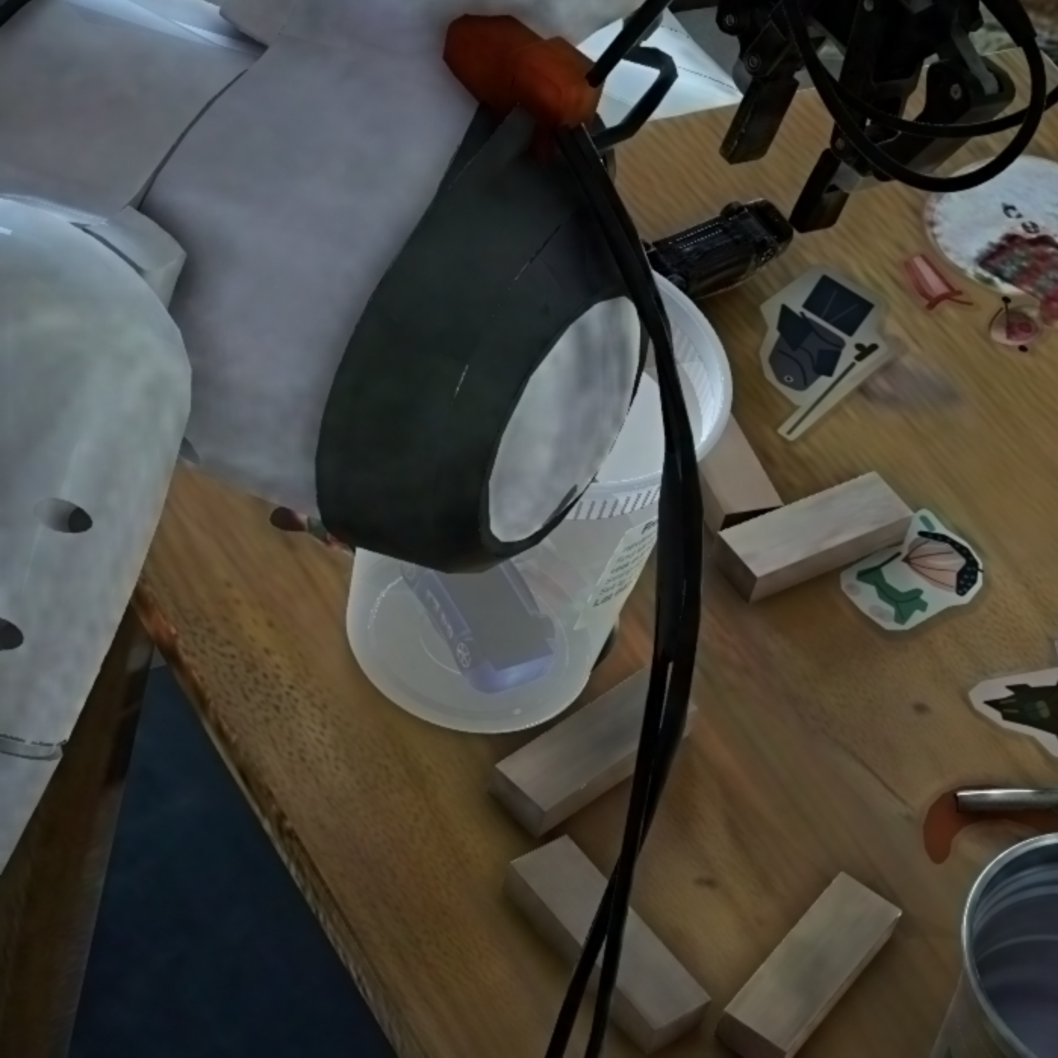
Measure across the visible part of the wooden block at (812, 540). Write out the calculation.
Real size ≈ 2.8 cm
Endpoints: (796, 501), (825, 571)
Size in pixels = √((825 - 796)² + (571 - 501)²) = 76 px
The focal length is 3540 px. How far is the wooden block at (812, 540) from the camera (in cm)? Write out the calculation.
Depth = focal length × real size / size in pixels = 3540 × 2.8 / 76 = 130.4 cm
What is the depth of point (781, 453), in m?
1.326
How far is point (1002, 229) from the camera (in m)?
1.454
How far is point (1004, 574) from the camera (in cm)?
131.1
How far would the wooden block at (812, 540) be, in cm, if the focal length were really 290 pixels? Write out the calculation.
Depth = focal length × real size / size in pixels = 290 × 2.8 / 76 = 10.7 cm
